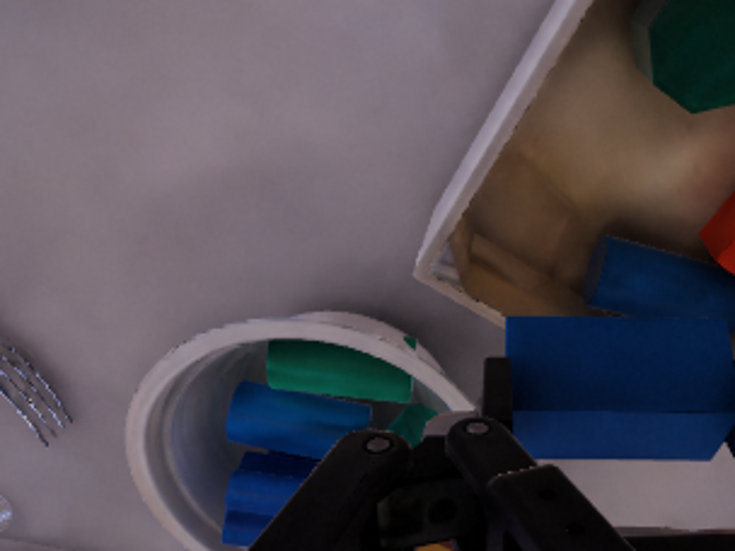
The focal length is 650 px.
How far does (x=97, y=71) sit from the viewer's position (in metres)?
0.29

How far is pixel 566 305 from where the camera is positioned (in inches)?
10.09

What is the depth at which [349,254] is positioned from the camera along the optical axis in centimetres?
29.4

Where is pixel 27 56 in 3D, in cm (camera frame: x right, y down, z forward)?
(-11.7, -7.5, 28.9)

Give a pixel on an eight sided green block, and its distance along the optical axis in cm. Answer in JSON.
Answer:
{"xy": [712, 44], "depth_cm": 19.1}

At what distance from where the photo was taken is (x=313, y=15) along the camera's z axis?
0.26 metres

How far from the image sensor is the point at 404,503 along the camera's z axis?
11.4cm

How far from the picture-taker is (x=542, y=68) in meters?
0.19

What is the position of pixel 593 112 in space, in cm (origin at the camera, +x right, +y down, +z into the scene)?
(8.7, -6.0, 24.4)

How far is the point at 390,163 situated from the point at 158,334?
0.462 ft

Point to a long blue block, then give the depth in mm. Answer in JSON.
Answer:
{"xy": [576, 402], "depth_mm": 148}

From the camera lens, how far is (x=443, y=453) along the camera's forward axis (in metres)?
0.12

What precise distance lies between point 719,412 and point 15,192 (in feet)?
0.95

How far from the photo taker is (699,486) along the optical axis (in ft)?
1.00

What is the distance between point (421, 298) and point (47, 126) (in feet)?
0.52
